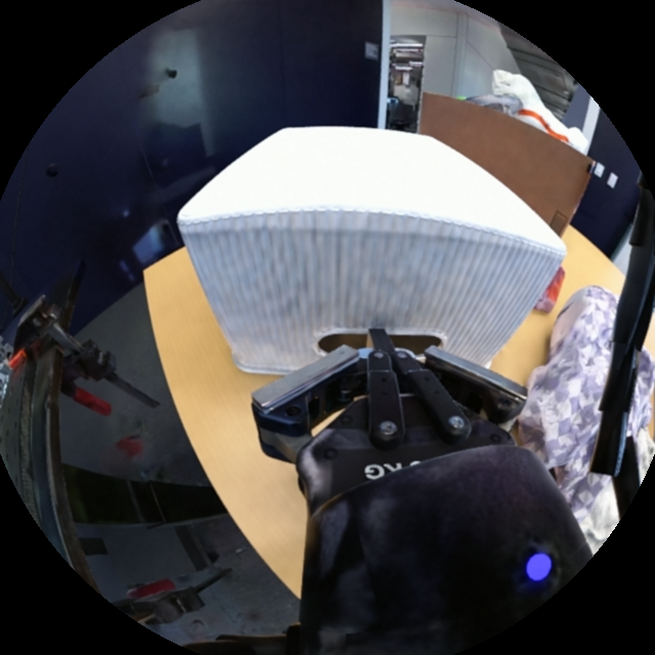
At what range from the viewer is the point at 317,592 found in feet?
0.086

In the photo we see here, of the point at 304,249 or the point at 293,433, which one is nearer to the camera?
the point at 293,433

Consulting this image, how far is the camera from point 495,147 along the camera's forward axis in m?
0.371

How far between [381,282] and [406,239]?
0.032 metres

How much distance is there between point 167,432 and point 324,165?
1.147 metres

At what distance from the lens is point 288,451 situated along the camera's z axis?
8.0cm

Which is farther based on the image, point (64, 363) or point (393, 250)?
point (64, 363)

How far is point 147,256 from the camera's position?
135.2 centimetres

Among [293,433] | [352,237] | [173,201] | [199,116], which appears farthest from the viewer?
[173,201]

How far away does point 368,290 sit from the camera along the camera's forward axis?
14.4 cm

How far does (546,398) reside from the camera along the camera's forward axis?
147mm

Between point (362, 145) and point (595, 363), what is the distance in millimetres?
356

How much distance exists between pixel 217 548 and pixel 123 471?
0.575 metres

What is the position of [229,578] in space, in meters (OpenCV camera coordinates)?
(-0.365, 0.938, 0.493)

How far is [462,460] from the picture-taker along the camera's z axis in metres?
0.037

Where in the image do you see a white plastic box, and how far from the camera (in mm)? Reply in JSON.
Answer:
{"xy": [471, 279], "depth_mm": 132}

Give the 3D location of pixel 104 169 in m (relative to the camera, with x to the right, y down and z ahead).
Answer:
(-1.311, -0.931, 0.760)

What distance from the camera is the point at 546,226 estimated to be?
4.78 inches
